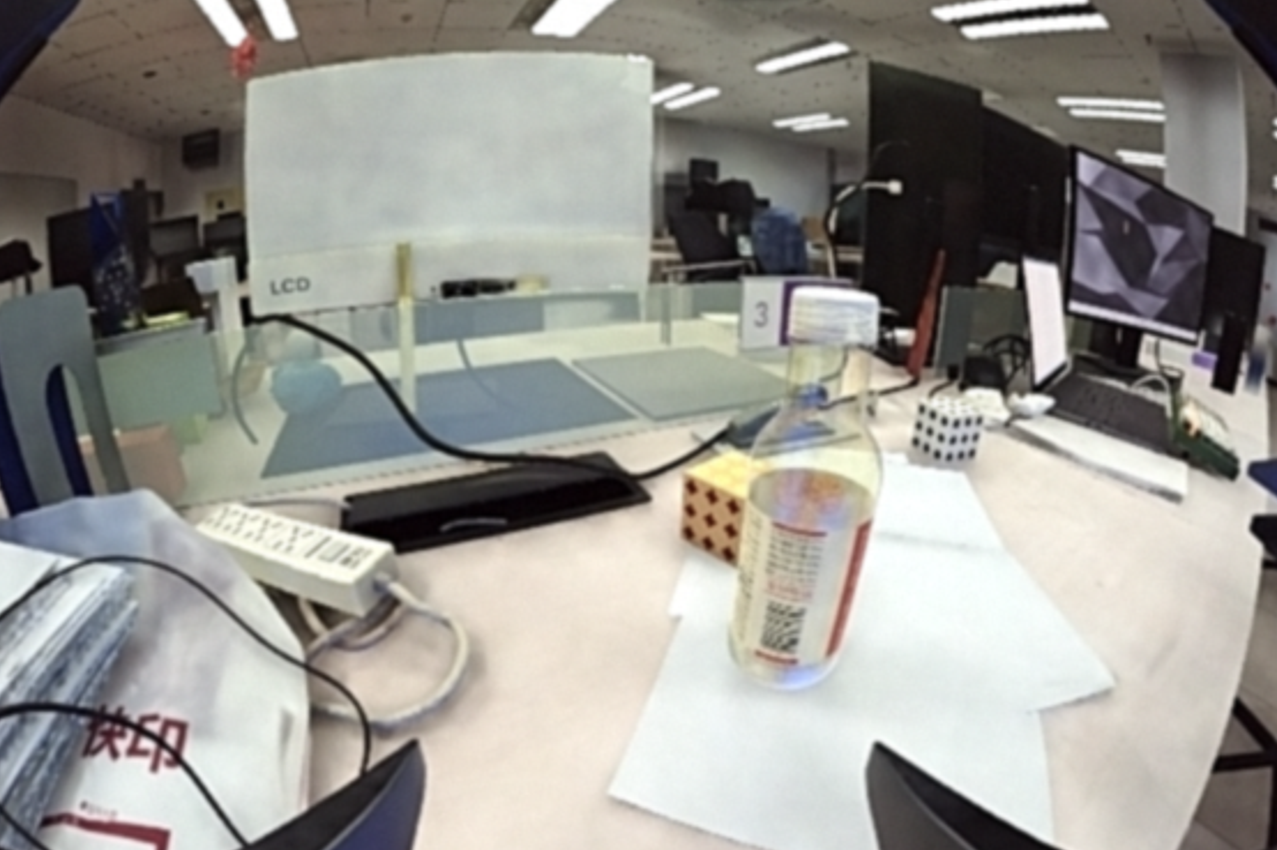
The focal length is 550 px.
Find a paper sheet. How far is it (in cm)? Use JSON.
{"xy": [927, 498], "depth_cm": 45.5}
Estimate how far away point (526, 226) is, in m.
0.64
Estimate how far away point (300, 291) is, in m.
0.59
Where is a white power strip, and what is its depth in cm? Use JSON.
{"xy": [257, 537], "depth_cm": 30.1}
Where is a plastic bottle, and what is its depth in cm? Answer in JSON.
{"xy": [791, 579], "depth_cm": 23.3}
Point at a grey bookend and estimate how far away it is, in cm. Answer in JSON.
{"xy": [49, 314], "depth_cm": 24.3}
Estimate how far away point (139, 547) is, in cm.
24.5
